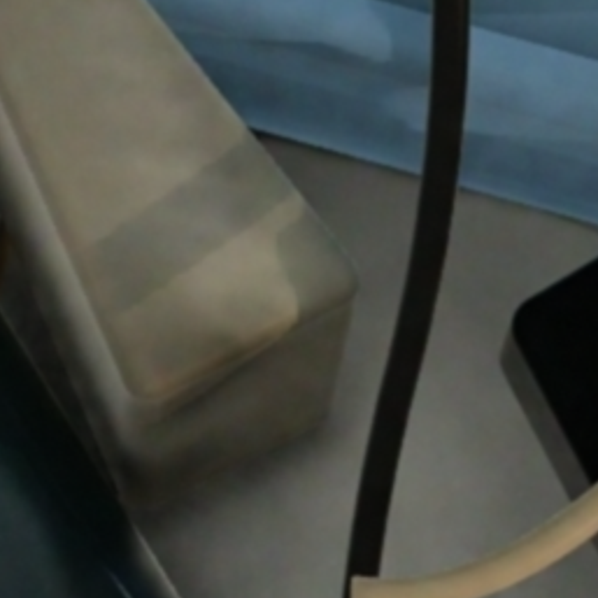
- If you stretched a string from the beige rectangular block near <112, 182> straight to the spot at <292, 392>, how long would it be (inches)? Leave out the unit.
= 2.8
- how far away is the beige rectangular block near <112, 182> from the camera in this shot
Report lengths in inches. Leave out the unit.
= 32.4
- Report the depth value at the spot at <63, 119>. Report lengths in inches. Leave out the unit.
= 32.5
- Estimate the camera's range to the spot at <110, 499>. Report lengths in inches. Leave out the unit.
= 34.2
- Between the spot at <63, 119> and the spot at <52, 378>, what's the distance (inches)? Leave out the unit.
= 4.1
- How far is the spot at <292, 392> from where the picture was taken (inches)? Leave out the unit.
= 34.2
